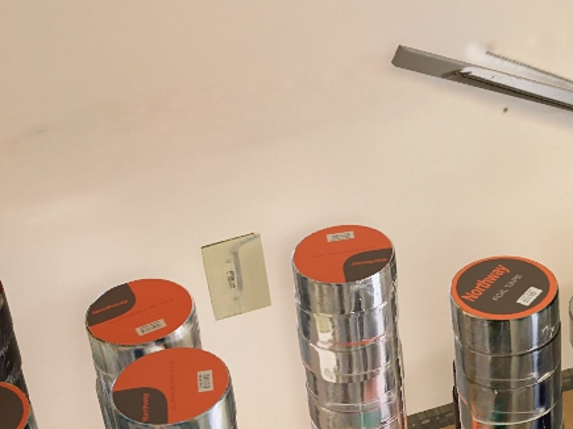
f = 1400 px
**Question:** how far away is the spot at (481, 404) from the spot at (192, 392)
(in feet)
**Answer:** It comes to 1.2 feet.

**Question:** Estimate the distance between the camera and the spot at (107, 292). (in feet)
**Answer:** Approximately 5.4 feet.

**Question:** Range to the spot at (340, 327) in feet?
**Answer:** The spot at (340, 327) sits about 5.4 feet away.

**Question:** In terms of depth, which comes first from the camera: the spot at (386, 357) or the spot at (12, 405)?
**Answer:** Looks like the spot at (12, 405).

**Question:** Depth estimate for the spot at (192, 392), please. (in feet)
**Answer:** 4.9 feet.

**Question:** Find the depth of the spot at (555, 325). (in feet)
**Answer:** 5.2 feet or so.

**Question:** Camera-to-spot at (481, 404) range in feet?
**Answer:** Maybe 5.3 feet.

